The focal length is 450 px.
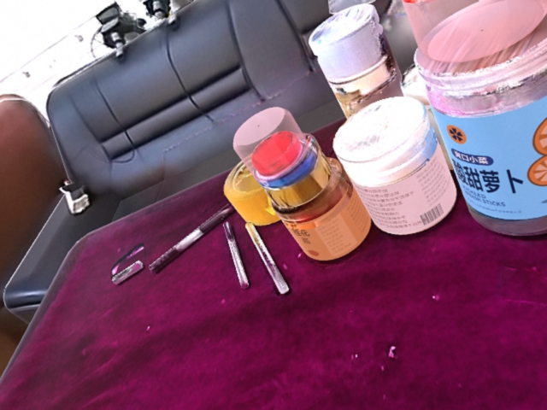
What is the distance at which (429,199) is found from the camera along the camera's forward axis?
413 mm

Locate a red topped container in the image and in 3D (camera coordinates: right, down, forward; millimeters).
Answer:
[277,137], at (3, -58, 386)

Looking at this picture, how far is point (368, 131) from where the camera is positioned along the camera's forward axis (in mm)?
411

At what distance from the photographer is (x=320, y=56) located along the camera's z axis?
467 mm

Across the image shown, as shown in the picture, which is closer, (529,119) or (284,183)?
(529,119)

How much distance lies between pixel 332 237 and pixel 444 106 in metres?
0.174

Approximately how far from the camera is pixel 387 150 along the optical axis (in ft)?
1.240

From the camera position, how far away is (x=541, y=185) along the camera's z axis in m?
0.335

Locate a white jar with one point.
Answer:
[410,190]

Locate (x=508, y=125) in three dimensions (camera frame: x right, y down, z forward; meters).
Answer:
(0.161, -0.054, 0.305)

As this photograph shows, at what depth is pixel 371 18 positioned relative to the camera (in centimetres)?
43.2

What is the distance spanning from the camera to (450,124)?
332mm

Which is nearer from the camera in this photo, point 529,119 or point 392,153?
point 529,119

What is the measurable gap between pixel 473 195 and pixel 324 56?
0.203 meters

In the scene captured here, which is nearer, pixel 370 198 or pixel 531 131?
pixel 531 131

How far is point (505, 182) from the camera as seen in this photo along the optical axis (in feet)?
1.117

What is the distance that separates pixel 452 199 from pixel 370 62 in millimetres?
158

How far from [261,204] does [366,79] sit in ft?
0.643

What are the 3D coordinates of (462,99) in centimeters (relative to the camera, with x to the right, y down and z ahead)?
(13.0, -7.3, 30.7)
